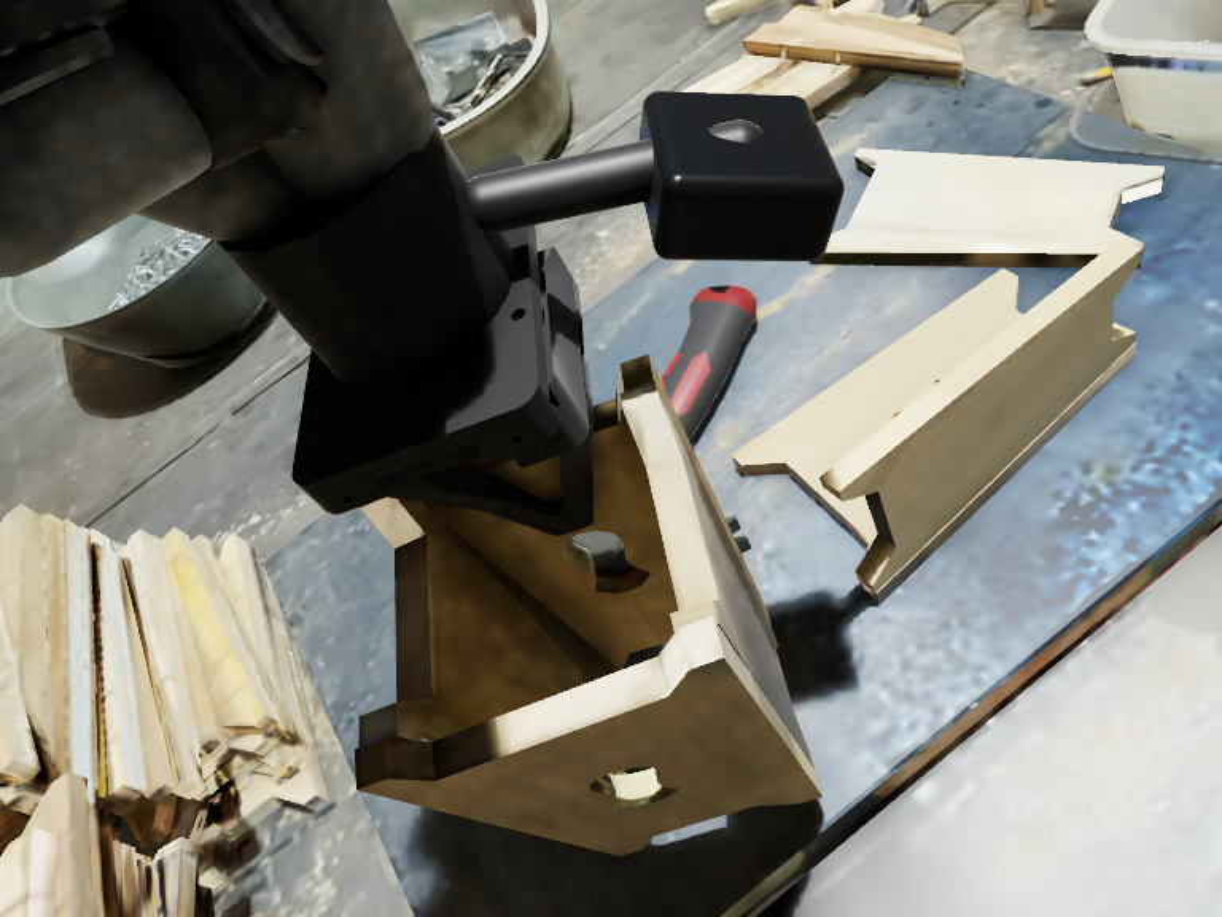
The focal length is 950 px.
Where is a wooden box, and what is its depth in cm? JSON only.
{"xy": [476, 671], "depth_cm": 29.1}
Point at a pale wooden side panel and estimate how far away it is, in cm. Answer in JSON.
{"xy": [922, 201], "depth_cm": 50.3}
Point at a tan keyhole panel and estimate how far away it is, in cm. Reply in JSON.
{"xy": [890, 475], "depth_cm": 34.5}
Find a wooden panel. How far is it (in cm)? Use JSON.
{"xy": [69, 799], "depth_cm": 32.4}
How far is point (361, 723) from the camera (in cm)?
24.9
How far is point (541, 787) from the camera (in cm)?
26.8
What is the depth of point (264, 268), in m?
0.21
